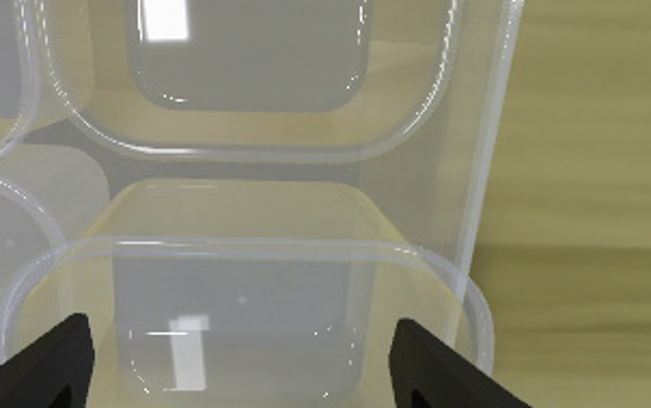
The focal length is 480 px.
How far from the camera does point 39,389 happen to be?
0.073m

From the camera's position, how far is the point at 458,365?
86 mm

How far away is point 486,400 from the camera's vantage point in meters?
0.076

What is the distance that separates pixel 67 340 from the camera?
0.277ft

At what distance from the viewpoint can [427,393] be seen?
9.1 centimetres

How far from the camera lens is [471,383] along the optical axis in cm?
8.1

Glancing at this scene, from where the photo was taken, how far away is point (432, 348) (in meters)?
0.092
